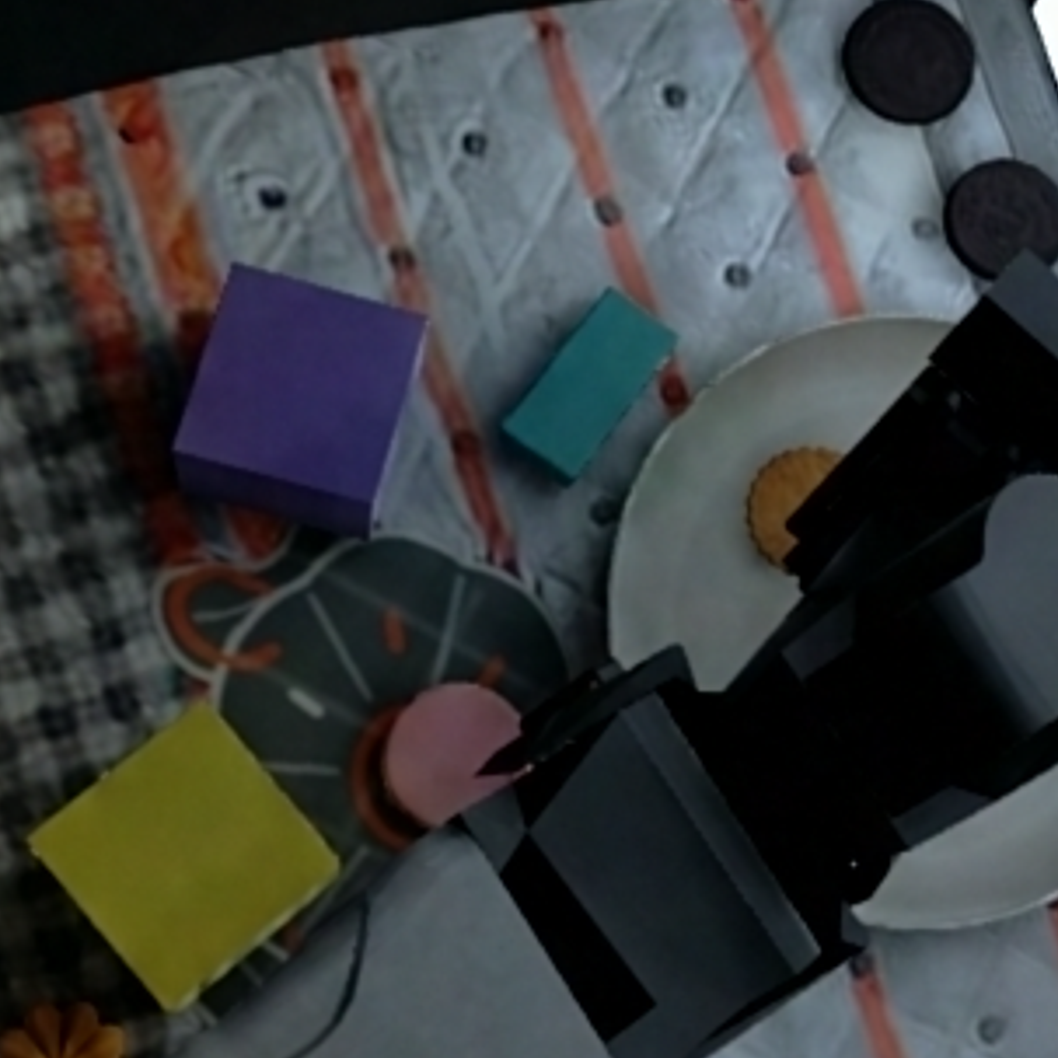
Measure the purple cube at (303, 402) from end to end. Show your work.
Real size ~ 6.1 cm
Edge pixels: (195, 372), (400, 430)
Apparent size = sqrt((400 - 195)**2 + (430 - 372)**2) = 213 px
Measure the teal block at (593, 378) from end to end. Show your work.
Real size ~ 6.1 cm
Edge pixels: (529, 464), (644, 311)
Apparent size = sqrt((644 - 529)**2 + (464 - 311)**2) = 191 px
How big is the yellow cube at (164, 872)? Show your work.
Real size ~ 6.0 cm
Edge pixels: (98, 928), (273, 782)
Apparent size = sqrt((273 - 98)**2 + (928 - 782)**2) = 228 px
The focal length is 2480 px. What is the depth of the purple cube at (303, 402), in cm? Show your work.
Depth = focal length * real size / apparent size = 2480 * 6.1 / 213 = 71.0 cm
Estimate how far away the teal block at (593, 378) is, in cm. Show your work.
Depth = focal length * real size / apparent size = 2480 * 6.1 / 191 = 79.2 cm
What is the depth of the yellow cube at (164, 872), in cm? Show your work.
Depth = focal length * real size / apparent size = 2480 * 6.0 / 228 = 65.3 cm
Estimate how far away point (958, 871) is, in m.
0.78
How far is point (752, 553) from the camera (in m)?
0.80
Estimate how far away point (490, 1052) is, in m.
0.48
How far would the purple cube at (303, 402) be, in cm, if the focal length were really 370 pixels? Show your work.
Depth = focal length * real size / apparent size = 370 * 6.1 / 213 = 10.6 cm
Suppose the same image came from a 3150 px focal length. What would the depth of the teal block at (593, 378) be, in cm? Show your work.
Depth = focal length * real size / apparent size = 3150 * 6.1 / 191 = 100.6 cm
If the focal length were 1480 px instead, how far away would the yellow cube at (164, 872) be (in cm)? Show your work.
Depth = focal length * real size / apparent size = 1480 * 6.0 / 228 = 38.9 cm
